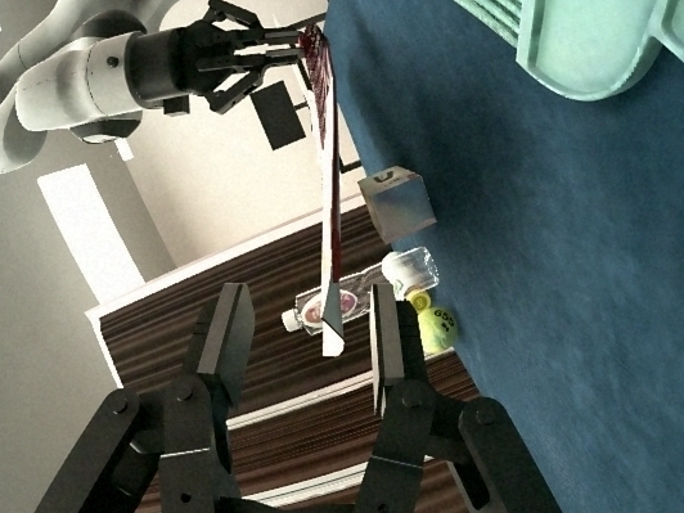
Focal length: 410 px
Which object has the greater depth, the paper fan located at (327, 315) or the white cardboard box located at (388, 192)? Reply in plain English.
Of the paper fan located at (327, 315) and the white cardboard box located at (388, 192), the more remote from the camera is the white cardboard box.
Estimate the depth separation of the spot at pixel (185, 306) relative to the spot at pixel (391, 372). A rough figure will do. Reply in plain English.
Relative to the camera, the spot at pixel (185, 306) is deeper than the spot at pixel (391, 372) by 43 in.
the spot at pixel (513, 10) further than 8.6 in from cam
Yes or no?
no
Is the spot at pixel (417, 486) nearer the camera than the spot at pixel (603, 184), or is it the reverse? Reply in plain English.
Of the spot at pixel (417, 486) and the spot at pixel (603, 184), the shallower in depth is the spot at pixel (417, 486).
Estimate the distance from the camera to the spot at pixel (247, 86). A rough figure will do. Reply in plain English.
The distance from the camera to the spot at pixel (247, 86) is 15 in.
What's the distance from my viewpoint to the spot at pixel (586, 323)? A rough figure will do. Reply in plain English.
Looking through the camera, the spot at pixel (586, 323) is about 7 in away.
